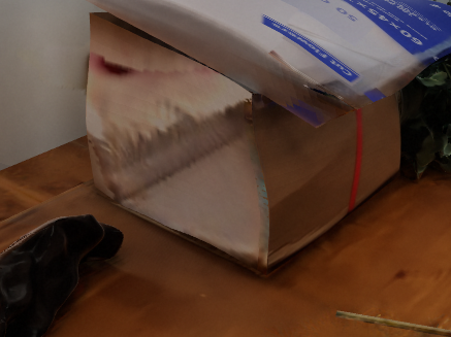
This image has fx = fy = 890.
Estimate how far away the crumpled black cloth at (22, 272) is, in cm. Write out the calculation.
Physical size ≈ 6.2 cm
Edges: (1, 253), (59, 307)
Apparent size = √((59 - 1)² + (307 - 253)²) = 79 px
Distance = focal length × physical size / apparent size = 890 × 6.2 / 79 = 69.8 cm
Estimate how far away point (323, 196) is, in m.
0.840
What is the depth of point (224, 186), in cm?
78.5
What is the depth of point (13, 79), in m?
1.609
